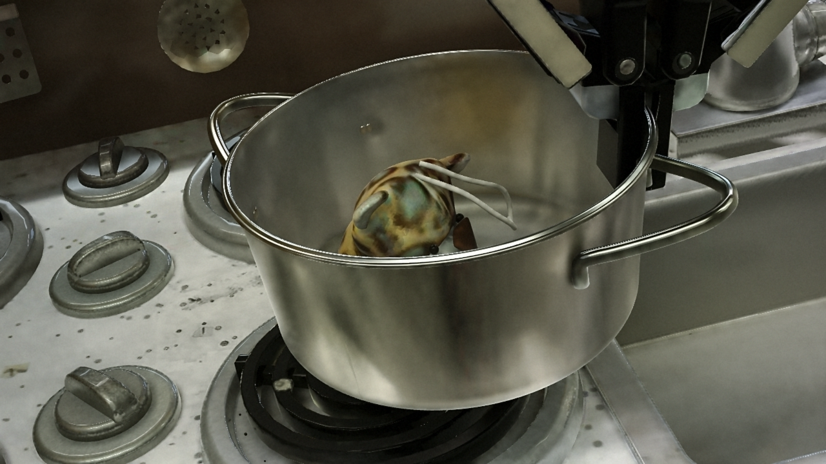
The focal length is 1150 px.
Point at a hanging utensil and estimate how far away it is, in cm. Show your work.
Location: (189, 60)
Opposite edges: (158, 36), (248, 36)
Size in the image = 248 - 158 = 90 px
Real size ≈ 4.2 cm
Depth = focal length · real size / size in the image = 1150 · 4.2 / 90 = 53.7 cm
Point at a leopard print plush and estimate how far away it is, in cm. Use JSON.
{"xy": [397, 216], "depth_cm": 32.5}
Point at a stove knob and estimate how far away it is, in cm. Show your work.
Location: (128, 397)
Opposite edges: (55, 402), (149, 407)
Size in the image = √((149 - 55)² + (407 - 402)²) = 94 px
Real size ≈ 3.5 cm
Depth = focal length · real size / size in the image = 1150 · 3.5 / 94 = 42.8 cm
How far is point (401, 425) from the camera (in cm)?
37.5
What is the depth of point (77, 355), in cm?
45.9
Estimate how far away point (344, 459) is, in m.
0.366
